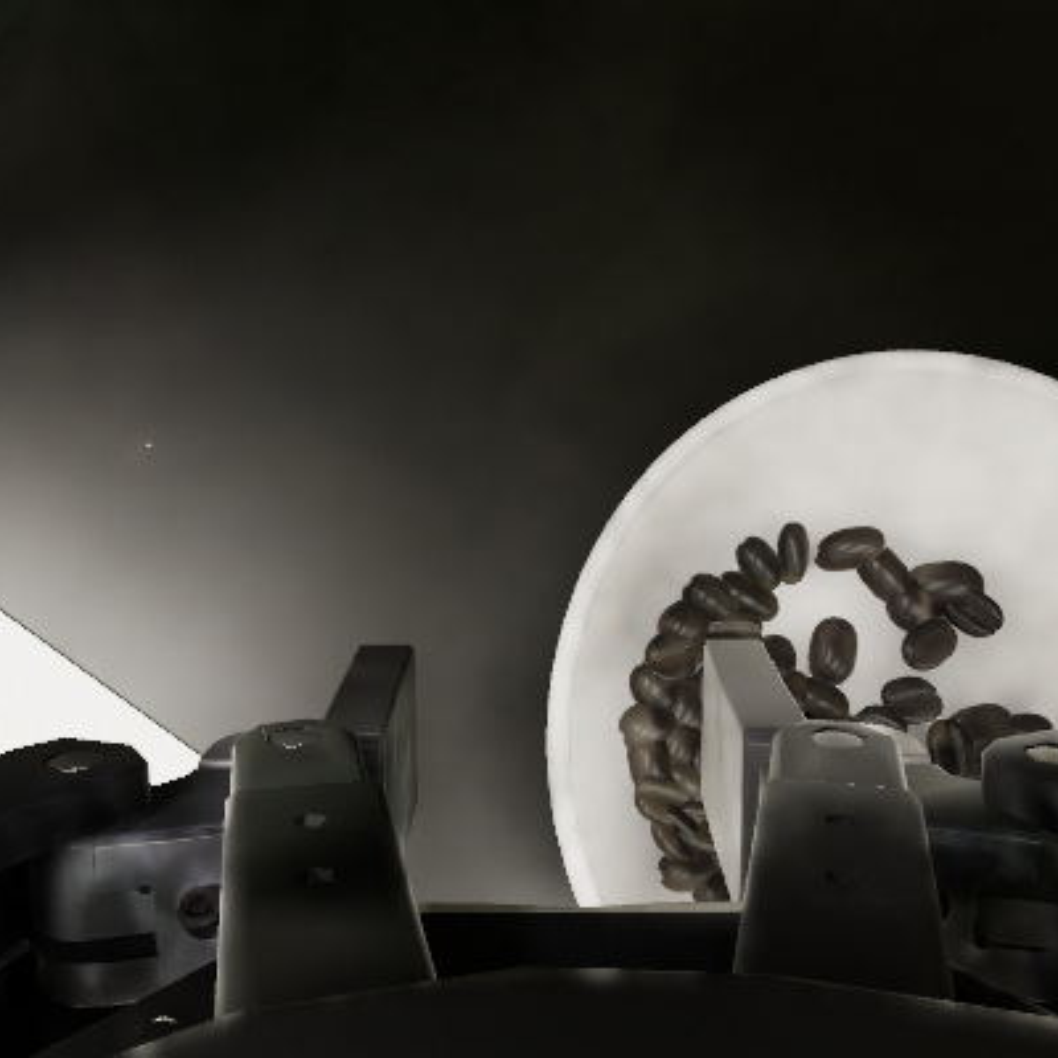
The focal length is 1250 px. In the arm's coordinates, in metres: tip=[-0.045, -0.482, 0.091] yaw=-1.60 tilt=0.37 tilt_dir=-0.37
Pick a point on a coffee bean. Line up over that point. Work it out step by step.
Coffee bean: at (826, 654)
Where the gripper would land: (551, 720)
Error right in the picture ≈ 0.055 m
Error up in the picture ≈ 0.013 m
Picture right, in the arm's axes = (cos(yaw), sin(yaw)) = (cos(-1.60), sin(-1.60)) = (-0.029, -1.000)
Picture up, in the arm's axes = (-sin(yaw), cos(yaw)) = (1.000, -0.029)
Move = error right × picture right + error up × picture up = 0.055 × (-0.029, -1.000) + 0.013 × (1.000, -0.029) = (0.011, -0.055) m
Goal = tip + move = (-0.045, -0.482) + (0.011, -0.055) = (-0.034, -0.537) m
Length of the move = √(0.011² + (-0.055)²) = 0.056 m
Already lined up (within 0.02 m)? 0.056 ≥ 0.02, so no
